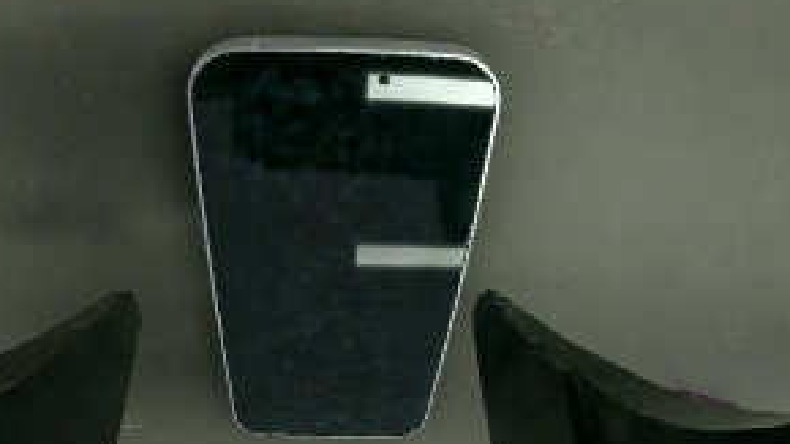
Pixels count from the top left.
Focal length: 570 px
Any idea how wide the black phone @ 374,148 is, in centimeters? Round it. roughly 7 centimeters
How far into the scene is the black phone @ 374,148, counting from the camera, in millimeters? I'd say 131 millimeters.
